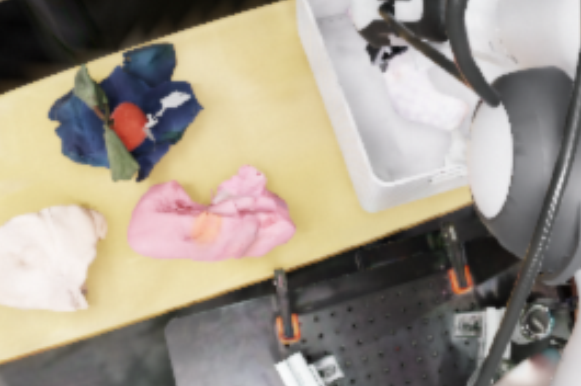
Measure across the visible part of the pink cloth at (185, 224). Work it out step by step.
Actual span ≈ 23.8 cm
Edge pixels: (127, 237), (286, 203)
Apparent span = sqrt((286 - 127)^2 + (237 - 203)^2) = 163 px
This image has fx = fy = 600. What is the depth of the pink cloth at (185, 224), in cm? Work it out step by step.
Distance = focal length * actual span / apparent span = 600 * 23.8 / 163 = 87.6 cm
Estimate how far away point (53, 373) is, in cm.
157.0
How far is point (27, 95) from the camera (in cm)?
100.8
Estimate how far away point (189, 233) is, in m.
0.85
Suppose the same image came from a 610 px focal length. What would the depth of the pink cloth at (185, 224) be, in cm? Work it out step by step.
Distance = focal length * actual span / apparent span = 610 * 23.8 / 163 = 89.1 cm
